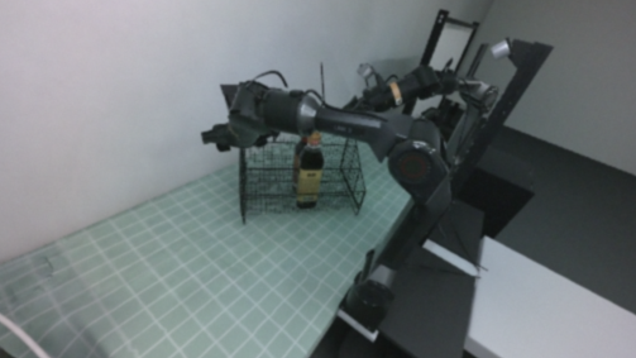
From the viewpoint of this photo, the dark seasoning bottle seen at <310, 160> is six hundred twenty-seven millimetres away.
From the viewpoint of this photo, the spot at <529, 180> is one thousand two hundred thirty millimetres away.
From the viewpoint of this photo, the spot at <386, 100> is five hundred sixty-three millimetres away.
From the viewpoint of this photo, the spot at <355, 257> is six hundred sixty-six millimetres away.
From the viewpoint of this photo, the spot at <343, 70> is one thousand two hundred eleven millimetres away.
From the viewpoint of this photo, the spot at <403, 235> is three hundred fifty-nine millimetres away.
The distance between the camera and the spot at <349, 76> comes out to one thousand two hundred eighty-six millimetres.
